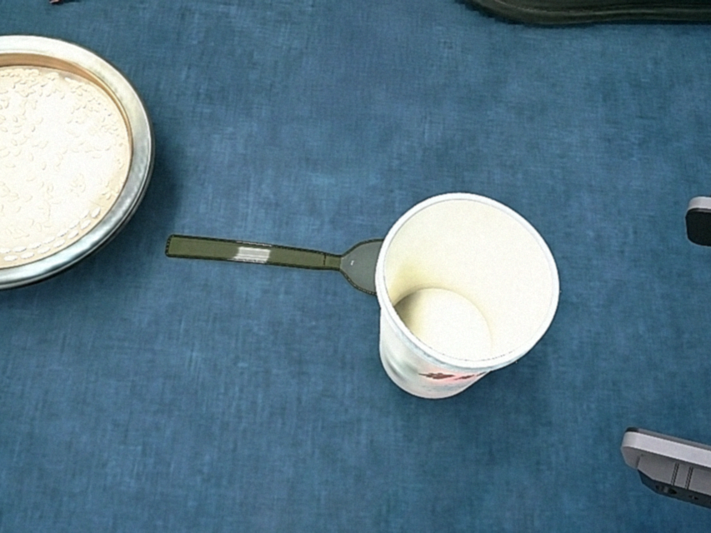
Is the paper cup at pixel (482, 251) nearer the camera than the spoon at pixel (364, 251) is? yes
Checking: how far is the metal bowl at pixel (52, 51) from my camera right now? roughly 380 mm
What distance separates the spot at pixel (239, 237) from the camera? roughly 390 mm
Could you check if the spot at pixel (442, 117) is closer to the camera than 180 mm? no
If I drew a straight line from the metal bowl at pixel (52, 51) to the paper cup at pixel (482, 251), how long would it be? roughly 231 mm
